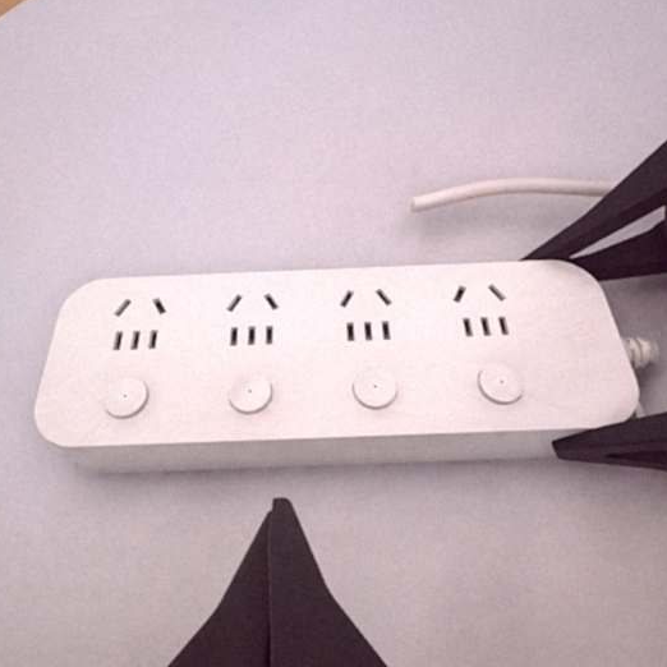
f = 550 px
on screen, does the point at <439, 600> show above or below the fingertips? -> below
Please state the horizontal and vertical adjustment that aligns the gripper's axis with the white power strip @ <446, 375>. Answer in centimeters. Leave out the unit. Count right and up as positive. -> [+5.5, -1.2]
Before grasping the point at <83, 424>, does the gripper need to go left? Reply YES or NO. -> YES
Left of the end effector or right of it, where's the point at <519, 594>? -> right
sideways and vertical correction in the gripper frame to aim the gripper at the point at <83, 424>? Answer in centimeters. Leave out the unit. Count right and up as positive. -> [-6.7, -2.5]
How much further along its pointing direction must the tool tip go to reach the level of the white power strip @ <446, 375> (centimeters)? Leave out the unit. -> 7.9
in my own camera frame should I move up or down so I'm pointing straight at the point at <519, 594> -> down
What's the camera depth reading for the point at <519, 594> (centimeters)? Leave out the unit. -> 17.8
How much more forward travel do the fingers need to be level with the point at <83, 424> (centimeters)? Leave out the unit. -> 7.2
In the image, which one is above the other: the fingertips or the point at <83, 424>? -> the point at <83, 424>
